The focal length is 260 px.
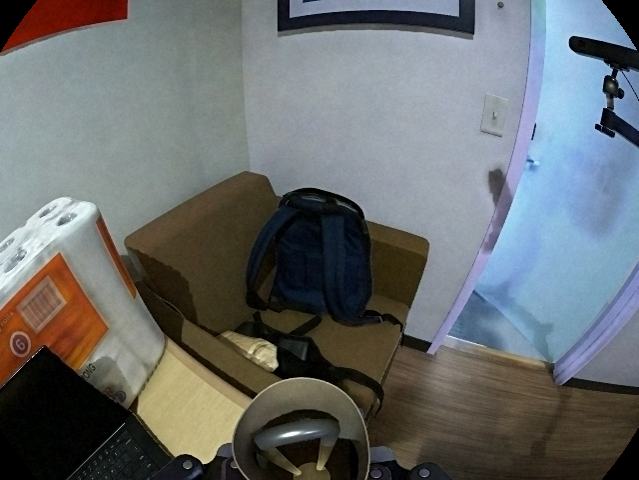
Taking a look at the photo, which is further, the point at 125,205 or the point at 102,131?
the point at 125,205

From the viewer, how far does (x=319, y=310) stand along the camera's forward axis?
0.845 meters

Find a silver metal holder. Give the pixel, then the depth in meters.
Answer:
(296, 430), 0.070 meters

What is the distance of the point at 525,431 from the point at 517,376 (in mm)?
333

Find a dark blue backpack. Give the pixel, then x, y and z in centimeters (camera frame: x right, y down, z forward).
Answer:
[318, 263], at (-0.5, 7.5, 81.6)

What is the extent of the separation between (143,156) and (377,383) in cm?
96.2

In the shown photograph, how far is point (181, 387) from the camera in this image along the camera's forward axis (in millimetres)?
345

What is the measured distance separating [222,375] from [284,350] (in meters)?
0.276

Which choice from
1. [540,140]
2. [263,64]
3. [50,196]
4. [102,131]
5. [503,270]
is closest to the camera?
[50,196]

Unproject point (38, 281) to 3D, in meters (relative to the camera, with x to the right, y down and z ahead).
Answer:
(-0.321, 0.047, 0.159)

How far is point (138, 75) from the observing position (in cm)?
47.8

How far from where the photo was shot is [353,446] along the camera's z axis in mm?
83

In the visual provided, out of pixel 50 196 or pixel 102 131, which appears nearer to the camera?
pixel 50 196

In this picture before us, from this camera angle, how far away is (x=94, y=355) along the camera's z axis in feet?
0.780

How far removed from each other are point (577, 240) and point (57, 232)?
1.694m

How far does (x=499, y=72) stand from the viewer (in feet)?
1.550

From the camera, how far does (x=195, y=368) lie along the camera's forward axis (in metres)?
0.381

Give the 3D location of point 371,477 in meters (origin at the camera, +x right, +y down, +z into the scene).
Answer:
(0.019, 0.088, 0.064)

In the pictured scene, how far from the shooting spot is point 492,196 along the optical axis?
2.203 ft
